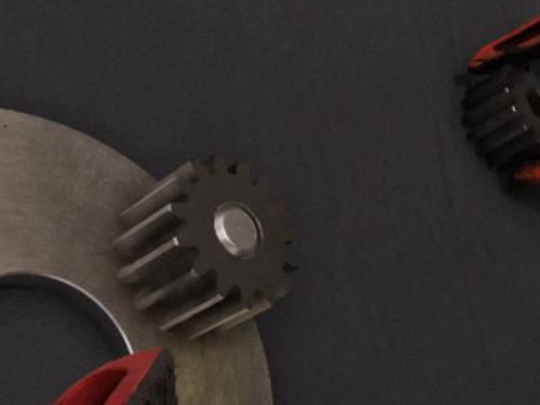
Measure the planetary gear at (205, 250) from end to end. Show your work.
Real size ≈ 4.6 cm
Edges: (134, 298), (279, 201)
Apparent size = √((279 - 134)² + (298 - 201)²) = 174 px
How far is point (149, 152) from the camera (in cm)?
28.3
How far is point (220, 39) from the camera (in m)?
0.325
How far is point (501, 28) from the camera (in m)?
0.481
